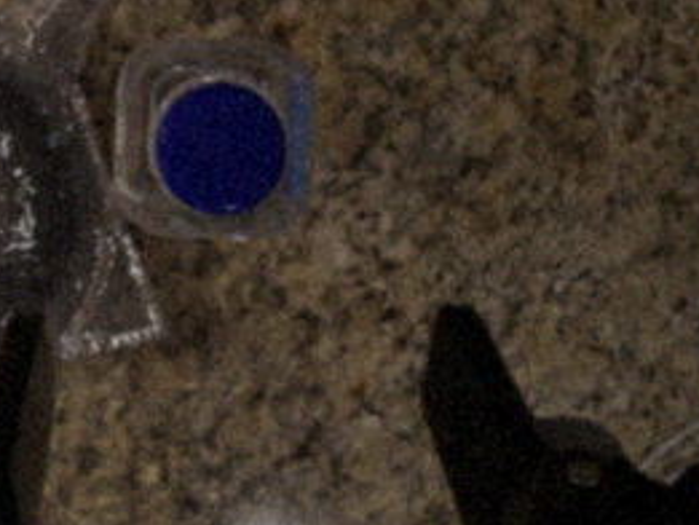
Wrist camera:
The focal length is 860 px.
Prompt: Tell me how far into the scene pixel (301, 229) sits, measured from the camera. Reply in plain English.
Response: Pixel (301, 229) is at a depth of 38.4cm.

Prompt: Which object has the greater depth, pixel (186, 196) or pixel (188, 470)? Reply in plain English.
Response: Between pixel (186, 196) and pixel (188, 470), the object deeper in the scene is pixel (188, 470).

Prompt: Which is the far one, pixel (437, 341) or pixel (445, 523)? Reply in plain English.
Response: Of pixel (437, 341) and pixel (445, 523), the one sitting further away is pixel (445, 523).

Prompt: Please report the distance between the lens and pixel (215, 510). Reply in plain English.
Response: Pixel (215, 510) is at a depth of 40.4cm.

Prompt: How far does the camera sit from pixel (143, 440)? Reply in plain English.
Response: The camera sees pixel (143, 440) at a depth of 39.0cm.

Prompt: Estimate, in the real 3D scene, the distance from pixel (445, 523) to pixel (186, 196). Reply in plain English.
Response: Going straight from pixel (445, 523) to pixel (186, 196) covers 29.0cm.

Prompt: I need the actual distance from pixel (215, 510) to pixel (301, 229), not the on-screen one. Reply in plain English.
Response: The distance separating pixel (215, 510) and pixel (301, 229) is roughly 14.3cm.

